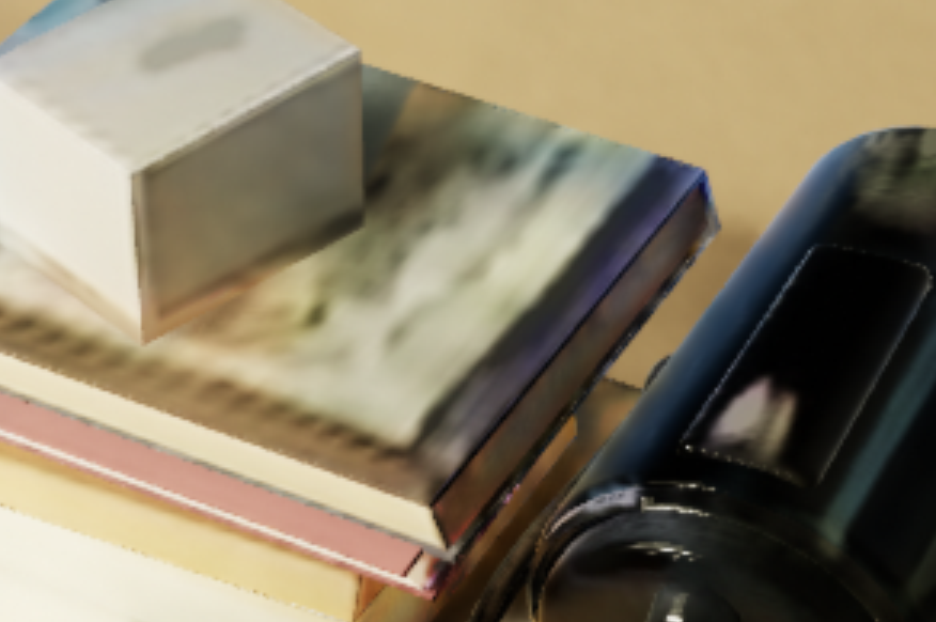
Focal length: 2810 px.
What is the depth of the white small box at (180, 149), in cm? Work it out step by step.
True span ≈ 9.4 cm
Opposite edges: (106, 3), (251, 288)
Span in the image = √((251 − 106)² + (288 − 3)²) = 320 px
Depth = focal length × true span ÷ span in the image = 2810 × 9.4 ÷ 320 = 82.5 cm
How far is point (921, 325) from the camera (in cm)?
74.0
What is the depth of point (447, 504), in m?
0.79
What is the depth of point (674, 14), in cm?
117.9
